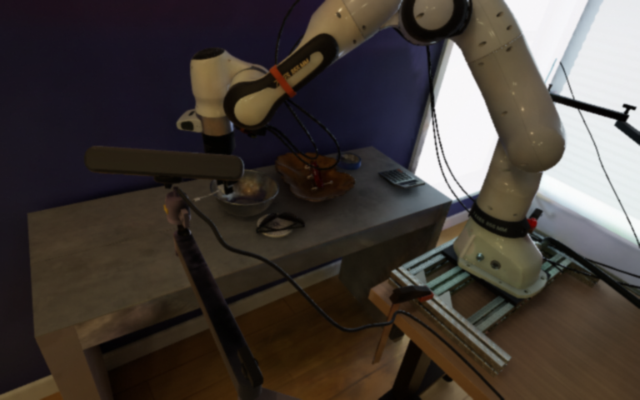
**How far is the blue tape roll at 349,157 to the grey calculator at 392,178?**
Approx. 0.7 feet.

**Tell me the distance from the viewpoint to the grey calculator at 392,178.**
Approx. 4.5 feet.

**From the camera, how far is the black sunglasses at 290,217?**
Approx. 3.6 feet.

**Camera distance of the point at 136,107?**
Approx. 3.4 feet.

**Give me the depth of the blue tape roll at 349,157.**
Approx. 4.9 feet.

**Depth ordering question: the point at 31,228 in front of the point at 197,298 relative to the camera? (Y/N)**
N.

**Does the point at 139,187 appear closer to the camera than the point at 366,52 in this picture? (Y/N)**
Y.

